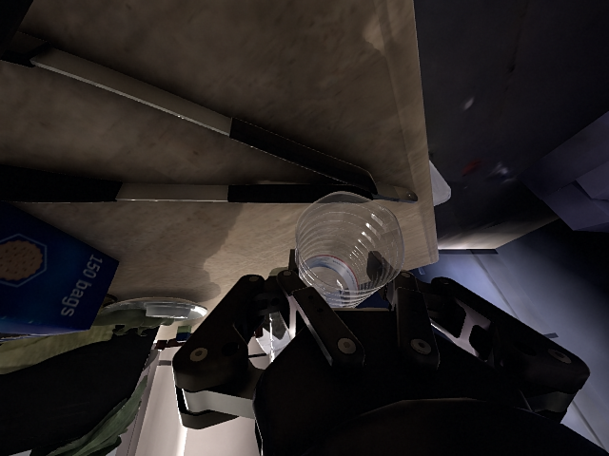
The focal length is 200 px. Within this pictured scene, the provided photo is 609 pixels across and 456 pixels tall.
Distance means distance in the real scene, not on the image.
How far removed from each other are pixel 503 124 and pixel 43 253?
1925 mm

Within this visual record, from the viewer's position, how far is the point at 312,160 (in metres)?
0.137

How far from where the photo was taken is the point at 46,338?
317 mm

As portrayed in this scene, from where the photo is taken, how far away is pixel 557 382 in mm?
65

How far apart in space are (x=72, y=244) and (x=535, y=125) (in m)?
2.123

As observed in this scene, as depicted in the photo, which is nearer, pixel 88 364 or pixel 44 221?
pixel 44 221

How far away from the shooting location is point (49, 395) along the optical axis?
12.57 inches

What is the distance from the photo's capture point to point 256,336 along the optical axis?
0.995 metres

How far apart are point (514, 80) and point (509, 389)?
160.5 cm

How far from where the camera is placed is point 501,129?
124.9cm

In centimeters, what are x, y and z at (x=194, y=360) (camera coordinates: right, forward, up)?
(-3.5, 6.2, -4.2)

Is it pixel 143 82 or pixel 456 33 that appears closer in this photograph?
pixel 143 82

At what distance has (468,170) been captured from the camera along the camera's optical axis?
1528 millimetres

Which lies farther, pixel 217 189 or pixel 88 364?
pixel 88 364

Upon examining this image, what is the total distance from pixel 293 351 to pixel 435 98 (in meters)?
1.390

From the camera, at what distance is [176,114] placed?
10.0cm

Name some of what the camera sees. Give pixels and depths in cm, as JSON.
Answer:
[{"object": "lid", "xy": [171, 312], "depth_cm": 35.3}, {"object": "clear plastic bottle", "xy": [363, 252], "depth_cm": 10.0}]

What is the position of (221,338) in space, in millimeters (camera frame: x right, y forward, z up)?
(-30, 71, -40)
